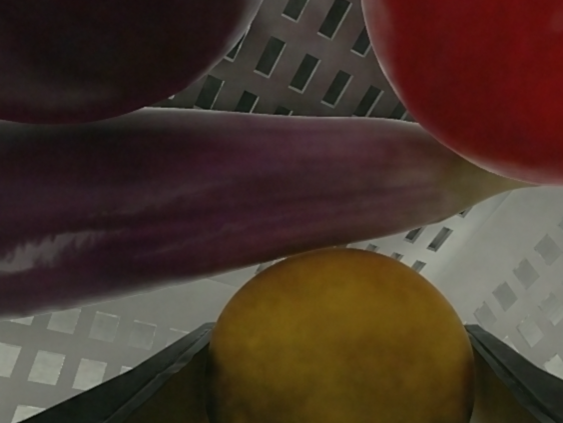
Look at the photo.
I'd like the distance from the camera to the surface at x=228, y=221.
Around 11.8 centimetres
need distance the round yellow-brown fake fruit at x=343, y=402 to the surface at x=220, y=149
Around 5.7 centimetres
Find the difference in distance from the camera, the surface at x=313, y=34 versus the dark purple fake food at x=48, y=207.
Around 2.1 centimetres
